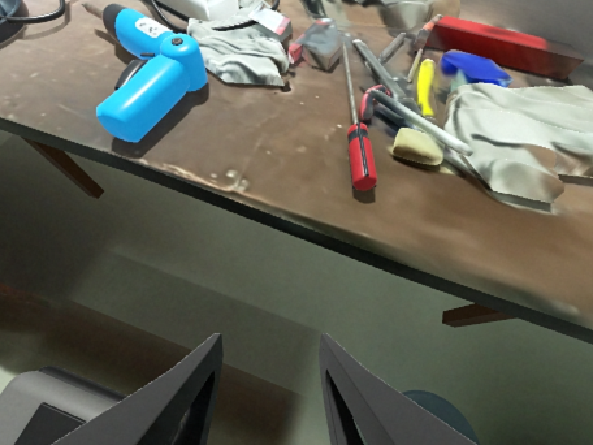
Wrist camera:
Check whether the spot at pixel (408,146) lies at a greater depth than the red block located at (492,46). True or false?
false
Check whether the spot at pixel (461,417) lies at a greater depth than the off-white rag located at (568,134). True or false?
true
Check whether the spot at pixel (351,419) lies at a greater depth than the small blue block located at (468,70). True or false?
false
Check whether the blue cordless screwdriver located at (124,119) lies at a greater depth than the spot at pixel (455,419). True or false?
false
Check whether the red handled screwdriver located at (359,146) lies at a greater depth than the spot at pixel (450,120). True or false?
false
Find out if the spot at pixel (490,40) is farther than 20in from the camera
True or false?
false
